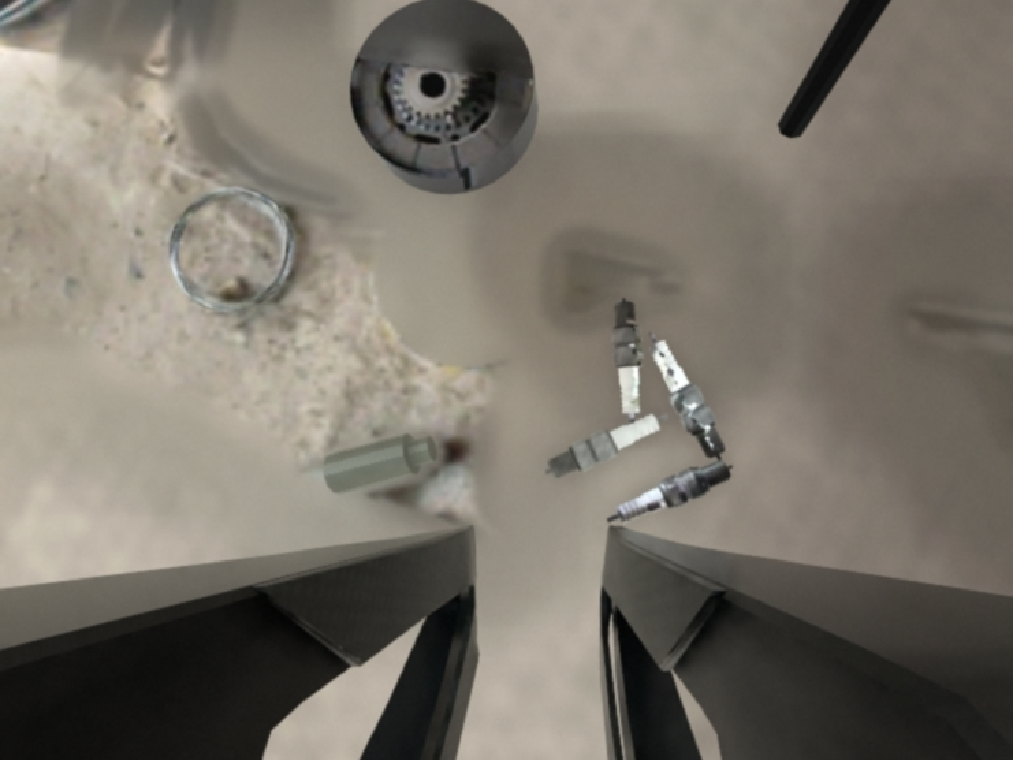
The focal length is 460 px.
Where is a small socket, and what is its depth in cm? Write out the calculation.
Location: (356, 473)
Opposite edges: (324, 476), (435, 447)
Span in the image = √((435 − 324)² + (476 − 447)²) = 115 px
Actual span ≈ 6.6 cm
Depth = focal length × actual span / span in the image = 460 × 6.6 / 115 = 26.4 cm
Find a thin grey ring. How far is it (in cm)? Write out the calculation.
Location: (177, 242)
Opposite edges: (169, 248), (293, 248)
Span in the image = 293 − 169 = 124 px
Actual span ≈ 8.6 cm
Depth = focal length × actual span / span in the image = 460 × 8.6 / 124 = 31.9 cm
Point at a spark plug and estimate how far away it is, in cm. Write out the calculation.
Location: (629, 342)
Opposite edges: (626, 301), (626, 412)
Span in the image = 412 − 301 = 111 px
Actual span ≈ 6.7 cm
Depth = focal length × actual span / span in the image = 460 × 6.7 / 111 = 27.8 cm
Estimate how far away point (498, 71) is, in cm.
28.5
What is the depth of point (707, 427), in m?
0.272
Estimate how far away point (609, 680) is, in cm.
6.7
